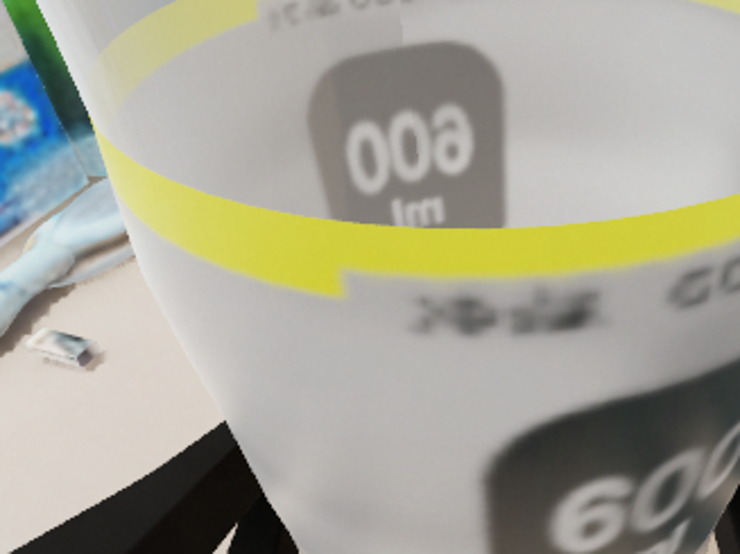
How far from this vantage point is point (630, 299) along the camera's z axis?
0.037m

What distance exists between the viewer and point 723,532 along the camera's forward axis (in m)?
0.092

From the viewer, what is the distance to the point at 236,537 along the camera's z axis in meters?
0.102

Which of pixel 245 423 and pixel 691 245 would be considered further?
pixel 245 423

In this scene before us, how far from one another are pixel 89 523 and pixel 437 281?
5.2 centimetres

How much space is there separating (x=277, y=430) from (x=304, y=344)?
0.013 m

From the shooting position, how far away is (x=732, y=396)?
0.152 feet

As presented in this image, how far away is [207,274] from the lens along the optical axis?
4.7 centimetres

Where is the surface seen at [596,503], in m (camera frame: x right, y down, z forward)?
(0.018, 0.018, 0.051)

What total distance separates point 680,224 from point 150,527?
5.8 cm

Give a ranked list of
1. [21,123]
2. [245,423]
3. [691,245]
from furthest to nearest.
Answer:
[21,123] > [245,423] > [691,245]

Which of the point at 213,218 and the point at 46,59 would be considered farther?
the point at 46,59

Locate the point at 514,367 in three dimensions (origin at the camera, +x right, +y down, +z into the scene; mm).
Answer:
(9, 6, 41)

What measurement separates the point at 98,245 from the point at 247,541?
287 millimetres

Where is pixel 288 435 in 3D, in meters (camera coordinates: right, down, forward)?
(-0.006, 0.012, 0.054)

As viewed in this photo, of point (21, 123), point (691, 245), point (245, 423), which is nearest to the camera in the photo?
point (691, 245)

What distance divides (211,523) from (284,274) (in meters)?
0.050

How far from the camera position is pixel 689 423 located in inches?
1.83

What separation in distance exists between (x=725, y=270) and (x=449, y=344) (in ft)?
0.058

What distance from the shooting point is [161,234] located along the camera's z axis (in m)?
0.049

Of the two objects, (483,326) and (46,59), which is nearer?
(483,326)

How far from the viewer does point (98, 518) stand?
0.241 feet

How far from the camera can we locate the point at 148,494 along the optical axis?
7.7 cm
